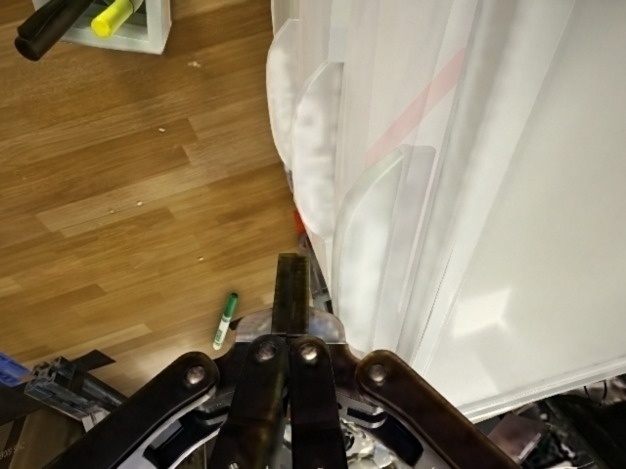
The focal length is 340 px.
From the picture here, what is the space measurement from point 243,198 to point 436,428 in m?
0.378

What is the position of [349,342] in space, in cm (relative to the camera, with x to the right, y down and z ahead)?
(1.6, 4.7, 14.7)

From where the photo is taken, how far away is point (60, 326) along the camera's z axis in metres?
0.491

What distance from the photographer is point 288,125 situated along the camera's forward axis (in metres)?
0.243

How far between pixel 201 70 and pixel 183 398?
1.043ft

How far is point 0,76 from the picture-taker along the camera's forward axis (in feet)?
0.951

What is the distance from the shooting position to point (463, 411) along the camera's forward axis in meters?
0.204

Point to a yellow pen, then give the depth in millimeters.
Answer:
(116, 18), 185 millimeters

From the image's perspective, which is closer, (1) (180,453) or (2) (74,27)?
(1) (180,453)

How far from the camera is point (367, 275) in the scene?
0.119m

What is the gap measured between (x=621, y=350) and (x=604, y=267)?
0.416 feet

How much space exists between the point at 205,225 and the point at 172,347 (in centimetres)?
27.3

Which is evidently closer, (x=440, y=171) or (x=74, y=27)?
(x=440, y=171)

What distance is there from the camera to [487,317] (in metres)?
0.139

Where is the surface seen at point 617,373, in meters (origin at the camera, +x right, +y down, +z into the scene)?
(0.206, 0.094, 0.230)

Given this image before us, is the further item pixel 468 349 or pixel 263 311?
pixel 468 349

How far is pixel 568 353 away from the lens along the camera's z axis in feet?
0.633

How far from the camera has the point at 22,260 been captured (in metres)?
0.407
